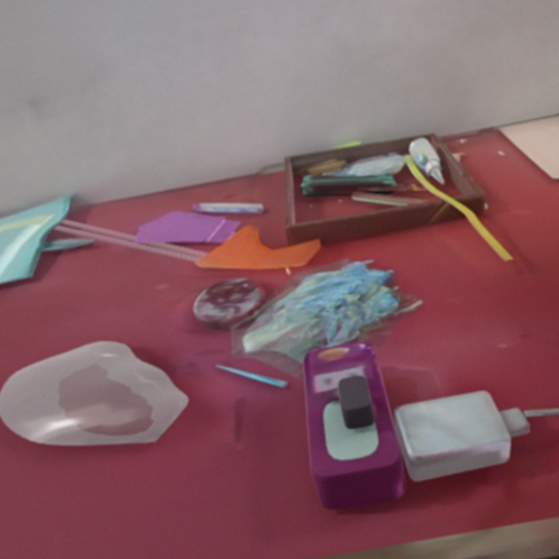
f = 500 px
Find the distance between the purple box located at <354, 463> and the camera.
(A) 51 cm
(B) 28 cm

(B) 28 cm

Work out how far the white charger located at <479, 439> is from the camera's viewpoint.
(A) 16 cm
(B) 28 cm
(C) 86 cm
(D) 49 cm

(B) 28 cm

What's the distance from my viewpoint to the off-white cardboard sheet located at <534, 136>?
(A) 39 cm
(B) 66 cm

(B) 66 cm

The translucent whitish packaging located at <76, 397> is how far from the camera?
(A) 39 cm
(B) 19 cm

(A) 39 cm

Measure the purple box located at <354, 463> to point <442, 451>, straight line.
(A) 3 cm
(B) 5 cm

(B) 5 cm

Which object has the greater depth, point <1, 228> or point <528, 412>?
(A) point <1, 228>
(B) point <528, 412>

(A) point <1, 228>

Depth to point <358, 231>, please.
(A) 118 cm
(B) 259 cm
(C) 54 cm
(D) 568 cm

(C) 54 cm

